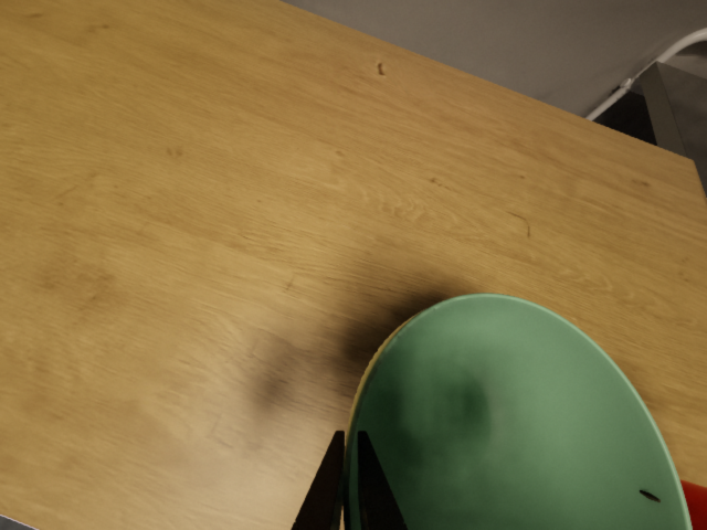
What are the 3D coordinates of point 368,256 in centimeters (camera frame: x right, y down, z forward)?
(1.6, -0.9, 21.9)

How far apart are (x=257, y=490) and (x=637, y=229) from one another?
51.7cm

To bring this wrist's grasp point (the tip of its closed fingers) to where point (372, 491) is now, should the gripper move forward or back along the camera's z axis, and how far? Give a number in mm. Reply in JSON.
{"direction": "back", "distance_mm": 27}

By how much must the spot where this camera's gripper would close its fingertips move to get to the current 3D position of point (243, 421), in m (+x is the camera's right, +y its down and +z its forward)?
(-0.083, 0.041, 0.065)

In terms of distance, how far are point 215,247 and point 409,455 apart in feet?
0.757

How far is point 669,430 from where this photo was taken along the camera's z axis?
0.198 metres

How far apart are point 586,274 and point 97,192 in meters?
0.538

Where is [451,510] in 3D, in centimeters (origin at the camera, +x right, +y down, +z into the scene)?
(5.8, 14.6, 12.3)

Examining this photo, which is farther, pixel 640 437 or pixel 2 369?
pixel 2 369

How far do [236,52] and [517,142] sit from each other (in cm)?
43.1

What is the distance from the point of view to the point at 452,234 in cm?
24.1

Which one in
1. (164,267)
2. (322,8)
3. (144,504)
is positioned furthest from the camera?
(322,8)

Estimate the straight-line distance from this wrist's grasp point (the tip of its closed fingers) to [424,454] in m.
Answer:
0.077

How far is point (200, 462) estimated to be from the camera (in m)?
0.150

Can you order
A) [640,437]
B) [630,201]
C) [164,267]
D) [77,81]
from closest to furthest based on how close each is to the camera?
1. [640,437]
2. [164,267]
3. [77,81]
4. [630,201]

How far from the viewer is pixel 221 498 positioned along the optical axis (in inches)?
5.71

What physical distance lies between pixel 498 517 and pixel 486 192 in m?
0.296

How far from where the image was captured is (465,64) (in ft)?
1.982

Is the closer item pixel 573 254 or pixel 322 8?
pixel 573 254

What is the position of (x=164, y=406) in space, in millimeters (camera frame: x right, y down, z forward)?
(-144, 108, 158)

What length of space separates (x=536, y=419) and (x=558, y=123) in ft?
1.456

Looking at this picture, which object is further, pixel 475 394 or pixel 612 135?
pixel 612 135

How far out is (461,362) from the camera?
0.155m

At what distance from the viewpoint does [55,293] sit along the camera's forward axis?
0.568 feet

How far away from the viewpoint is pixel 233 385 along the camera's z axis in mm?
167

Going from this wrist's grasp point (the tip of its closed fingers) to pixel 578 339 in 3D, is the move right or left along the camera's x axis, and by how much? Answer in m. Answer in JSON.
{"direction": "right", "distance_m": 0.119}

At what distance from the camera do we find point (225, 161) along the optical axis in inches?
9.28
